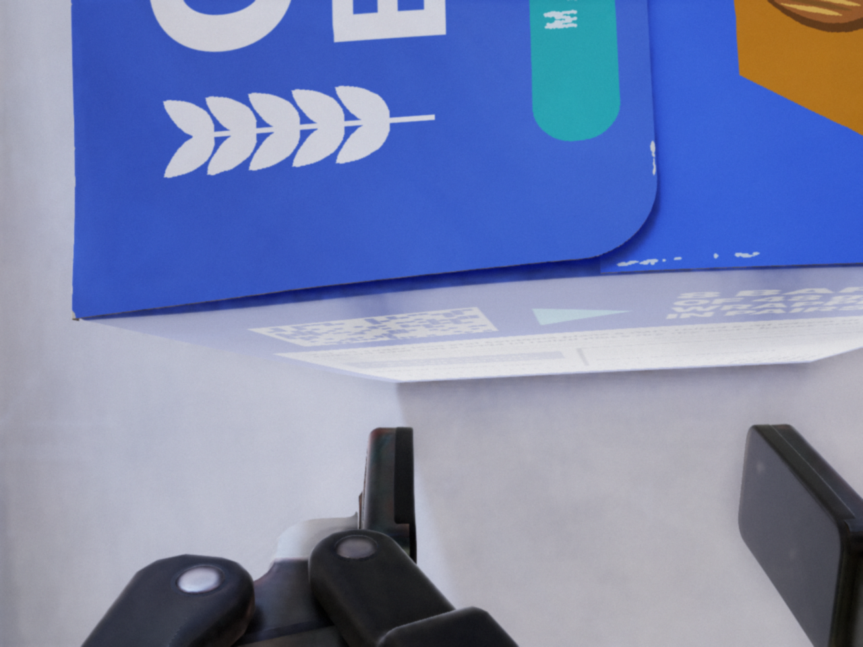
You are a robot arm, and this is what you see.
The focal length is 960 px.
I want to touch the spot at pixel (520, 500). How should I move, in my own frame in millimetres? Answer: left: 4; down: 27; forward: 39
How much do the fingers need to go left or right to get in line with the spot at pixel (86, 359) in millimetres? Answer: left: 108
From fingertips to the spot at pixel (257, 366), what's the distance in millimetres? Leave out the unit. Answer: 91
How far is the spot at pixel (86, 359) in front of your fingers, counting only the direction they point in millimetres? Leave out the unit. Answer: 73
